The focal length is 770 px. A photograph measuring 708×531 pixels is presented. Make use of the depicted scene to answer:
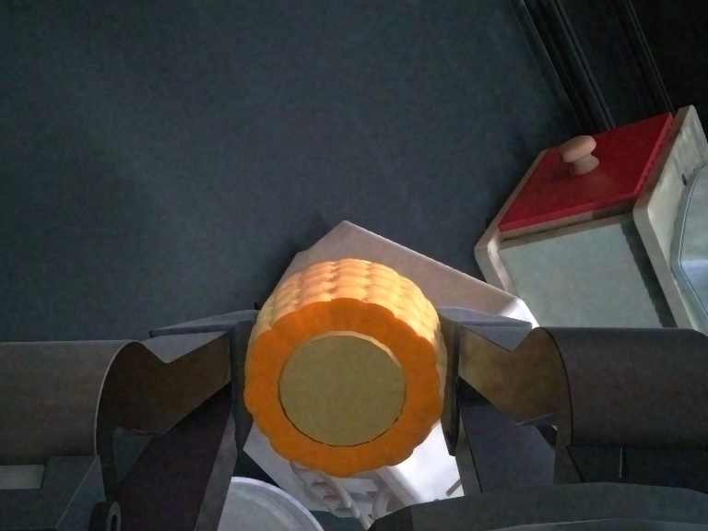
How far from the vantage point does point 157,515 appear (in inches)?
4.66

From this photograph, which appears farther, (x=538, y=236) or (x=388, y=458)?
(x=538, y=236)

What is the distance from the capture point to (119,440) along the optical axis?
0.911 feet

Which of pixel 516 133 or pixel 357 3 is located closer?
pixel 357 3

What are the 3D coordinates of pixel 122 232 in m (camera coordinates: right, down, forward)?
(-0.089, -0.012, 0.293)

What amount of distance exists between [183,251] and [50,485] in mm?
241

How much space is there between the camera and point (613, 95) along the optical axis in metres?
0.722

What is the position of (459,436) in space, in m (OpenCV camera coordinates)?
(0.018, 0.030, 0.134)

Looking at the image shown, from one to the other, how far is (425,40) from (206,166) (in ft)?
0.694

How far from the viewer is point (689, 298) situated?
17.06 inches

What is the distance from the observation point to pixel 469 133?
50.5cm

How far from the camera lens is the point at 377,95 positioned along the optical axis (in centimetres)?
43.4

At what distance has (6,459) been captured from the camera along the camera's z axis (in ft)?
0.271

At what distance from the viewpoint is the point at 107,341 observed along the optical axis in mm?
91

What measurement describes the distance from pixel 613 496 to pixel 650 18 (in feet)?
2.642

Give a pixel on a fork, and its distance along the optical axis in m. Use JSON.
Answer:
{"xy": [342, 499], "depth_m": 0.221}

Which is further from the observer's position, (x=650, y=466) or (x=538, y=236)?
(x=538, y=236)

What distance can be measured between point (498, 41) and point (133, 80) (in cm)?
32.8
